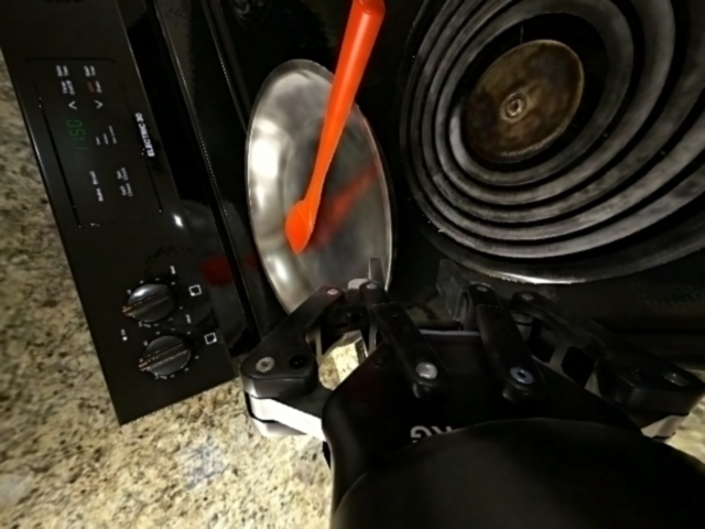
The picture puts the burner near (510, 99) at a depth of 0.156 m.
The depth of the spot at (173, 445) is 0.395 m.
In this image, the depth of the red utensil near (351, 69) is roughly 0.158 m.
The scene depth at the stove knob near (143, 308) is 0.321 m.
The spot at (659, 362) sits 0.080 m from the camera.
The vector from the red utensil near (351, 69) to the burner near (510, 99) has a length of 0.099 m.
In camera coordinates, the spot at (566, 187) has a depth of 0.144 m.
